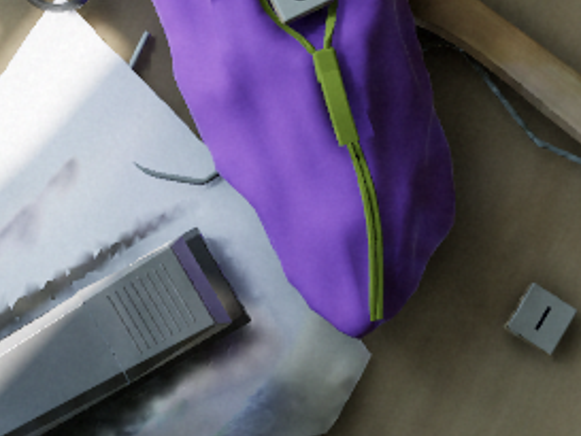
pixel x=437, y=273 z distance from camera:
26.7 in.
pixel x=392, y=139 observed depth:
25.1 in.
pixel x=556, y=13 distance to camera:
27.4 in.
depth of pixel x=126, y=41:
26.5 in.
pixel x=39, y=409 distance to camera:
23.6 in.
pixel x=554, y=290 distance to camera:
26.9 in.
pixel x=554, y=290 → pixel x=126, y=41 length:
6.9 in.
